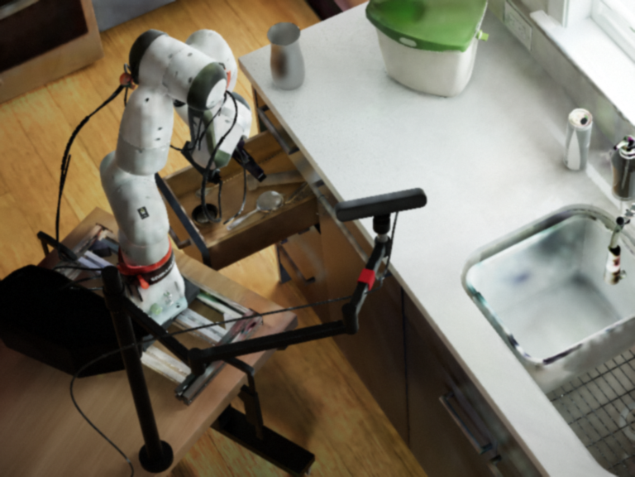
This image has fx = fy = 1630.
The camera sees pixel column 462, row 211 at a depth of 12.3 feet.
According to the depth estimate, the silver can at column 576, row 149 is 12.3 feet from the camera.
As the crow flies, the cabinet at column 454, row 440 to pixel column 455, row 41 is 3.1 feet.
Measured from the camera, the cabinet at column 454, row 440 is 12.8 feet away.
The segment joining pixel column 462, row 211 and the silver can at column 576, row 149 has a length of 1.0 feet.
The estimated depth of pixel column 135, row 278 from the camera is 12.1 feet.
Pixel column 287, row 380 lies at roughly 15.1 feet from the camera.
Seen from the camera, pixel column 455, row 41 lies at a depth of 12.4 feet.
